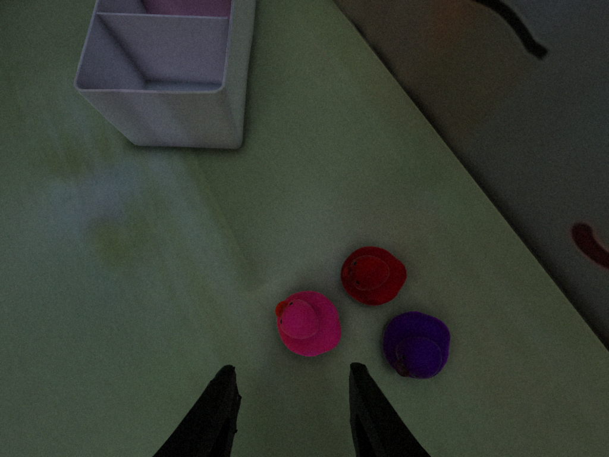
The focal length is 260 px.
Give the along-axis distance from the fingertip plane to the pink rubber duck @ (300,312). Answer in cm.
Approx. 7.4 cm
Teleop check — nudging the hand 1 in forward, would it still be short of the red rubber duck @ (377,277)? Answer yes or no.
Yes
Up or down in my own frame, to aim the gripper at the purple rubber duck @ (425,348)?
Down
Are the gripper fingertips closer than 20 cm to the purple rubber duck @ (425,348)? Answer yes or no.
Yes
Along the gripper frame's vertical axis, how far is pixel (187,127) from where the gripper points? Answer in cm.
7.5 cm up
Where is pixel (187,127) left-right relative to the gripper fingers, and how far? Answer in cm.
9.3 cm left
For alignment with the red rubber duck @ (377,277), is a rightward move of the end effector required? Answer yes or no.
Yes
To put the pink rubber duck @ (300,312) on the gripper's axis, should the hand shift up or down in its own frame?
Down
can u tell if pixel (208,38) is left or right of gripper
Left
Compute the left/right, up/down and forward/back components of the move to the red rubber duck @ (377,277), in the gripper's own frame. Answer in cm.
5.8 cm right; 1.9 cm down; 8.7 cm forward
